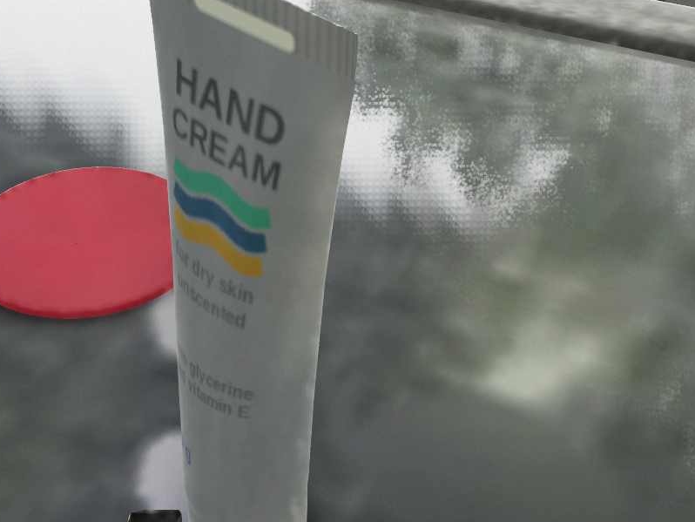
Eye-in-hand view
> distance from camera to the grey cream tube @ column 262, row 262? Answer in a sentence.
The grey cream tube @ column 262, row 262 sits about 0.209 m away.
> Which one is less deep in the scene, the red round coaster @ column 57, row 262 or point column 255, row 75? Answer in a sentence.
Point column 255, row 75 is nearer.
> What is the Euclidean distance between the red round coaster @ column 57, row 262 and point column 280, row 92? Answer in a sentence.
It's about 0.205 m.
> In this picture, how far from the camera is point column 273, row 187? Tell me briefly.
About 0.199 m.
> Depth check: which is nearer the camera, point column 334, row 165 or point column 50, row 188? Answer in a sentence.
The closer one is point column 334, row 165.
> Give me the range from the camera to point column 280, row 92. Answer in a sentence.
It's about 0.189 m away.
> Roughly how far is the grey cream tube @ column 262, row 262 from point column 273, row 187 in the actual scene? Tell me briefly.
Straight line: 0.018 m.
